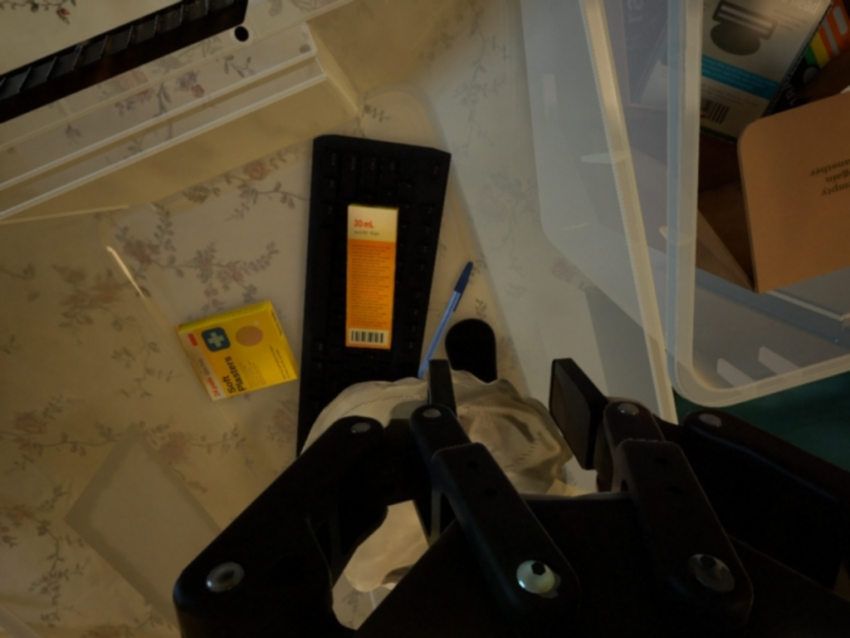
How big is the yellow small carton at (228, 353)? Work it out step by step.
Real span: about 9.3 cm
Edges: (194, 363), (286, 338)
Span in pixels = sqrt((286 - 194)^2 + (363 - 338)^2) = 95 px
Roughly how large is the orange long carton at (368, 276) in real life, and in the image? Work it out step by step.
Real span: about 13.4 cm
Edges: (365, 347), (373, 204)
Span in pixels = sqrt((373 - 365)^2 + (347 - 204)^2) = 143 px
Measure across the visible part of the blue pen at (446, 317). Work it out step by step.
Real span: about 14.6 cm
Edges: (420, 379), (471, 261)
Span in pixels = sqrt((471 - 420)^2 + (379 - 261)^2) = 129 px
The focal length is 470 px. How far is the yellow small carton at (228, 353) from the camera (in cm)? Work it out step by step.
Depth = focal length * real span / span in pixels = 470 * 9.3 / 95 = 46.0 cm
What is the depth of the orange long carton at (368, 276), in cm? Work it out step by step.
Depth = focal length * real span / span in pixels = 470 * 13.4 / 143 = 44.0 cm
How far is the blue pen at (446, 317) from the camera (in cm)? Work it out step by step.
Depth = focal length * real span / span in pixels = 470 * 14.6 / 129 = 53.2 cm
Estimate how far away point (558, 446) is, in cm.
46.2
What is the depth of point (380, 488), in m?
0.12
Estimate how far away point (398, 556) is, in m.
0.35
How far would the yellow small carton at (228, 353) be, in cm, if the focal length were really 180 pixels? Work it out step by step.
Depth = focal length * real span / span in pixels = 180 * 9.3 / 95 = 17.6 cm
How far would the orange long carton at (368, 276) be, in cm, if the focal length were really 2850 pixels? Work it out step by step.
Depth = focal length * real span / span in pixels = 2850 * 13.4 / 143 = 267.1 cm
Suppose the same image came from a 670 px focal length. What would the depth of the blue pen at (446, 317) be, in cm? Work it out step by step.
Depth = focal length * real span / span in pixels = 670 * 14.6 / 129 = 75.8 cm
